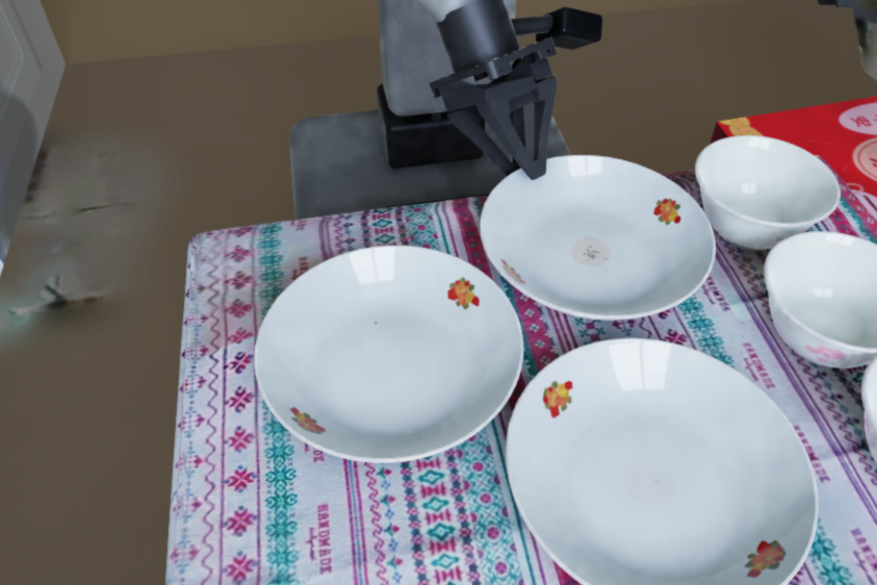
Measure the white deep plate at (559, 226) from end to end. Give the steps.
Physical span ≈ 17.7 cm
Edge pixels: (480, 218), (714, 257)
Span in the image = √((714 − 480)² + (257 − 218)²) = 237 px
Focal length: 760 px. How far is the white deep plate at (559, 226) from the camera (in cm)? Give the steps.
Distance = focal length × physical span / span in the image = 760 × 17.7 / 237 = 56.8 cm
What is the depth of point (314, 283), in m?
0.553
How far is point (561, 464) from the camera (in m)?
0.475
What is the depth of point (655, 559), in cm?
43.4
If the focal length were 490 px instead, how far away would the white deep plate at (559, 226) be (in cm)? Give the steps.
Distance = focal length × physical span / span in the image = 490 × 17.7 / 237 = 36.6 cm
